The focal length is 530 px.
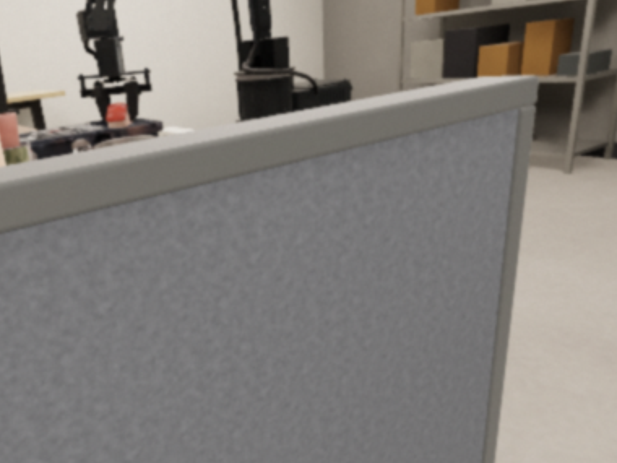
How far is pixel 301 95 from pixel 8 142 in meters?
0.457

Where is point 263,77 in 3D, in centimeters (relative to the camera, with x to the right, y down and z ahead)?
(-7.0, -24.0, 82.9)

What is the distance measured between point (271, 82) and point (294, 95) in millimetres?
52

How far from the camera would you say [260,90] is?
0.840 metres

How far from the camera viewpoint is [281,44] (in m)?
0.826

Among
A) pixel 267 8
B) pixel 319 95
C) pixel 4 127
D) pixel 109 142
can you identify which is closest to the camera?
pixel 4 127

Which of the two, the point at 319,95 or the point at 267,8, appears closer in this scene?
the point at 267,8

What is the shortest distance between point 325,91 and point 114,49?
37.6 cm

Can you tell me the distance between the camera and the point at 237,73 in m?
0.842

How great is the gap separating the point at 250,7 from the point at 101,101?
0.286m

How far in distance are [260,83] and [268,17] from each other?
103 mm

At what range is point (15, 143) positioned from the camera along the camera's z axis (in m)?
0.670

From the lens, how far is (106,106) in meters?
0.690

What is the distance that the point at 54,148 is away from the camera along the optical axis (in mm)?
777

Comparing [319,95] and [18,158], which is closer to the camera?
[18,158]

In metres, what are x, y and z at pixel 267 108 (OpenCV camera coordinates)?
(-0.066, -0.197, 0.850)

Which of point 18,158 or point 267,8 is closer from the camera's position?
point 18,158

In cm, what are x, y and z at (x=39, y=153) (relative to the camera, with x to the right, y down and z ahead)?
(-41.6, -12.4, 76.4)

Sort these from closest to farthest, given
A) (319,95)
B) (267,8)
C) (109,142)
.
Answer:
(109,142)
(267,8)
(319,95)

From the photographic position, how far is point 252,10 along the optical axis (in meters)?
0.822

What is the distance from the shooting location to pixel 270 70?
0.798 meters

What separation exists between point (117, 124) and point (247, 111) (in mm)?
241

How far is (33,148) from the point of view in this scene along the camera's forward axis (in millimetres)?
756
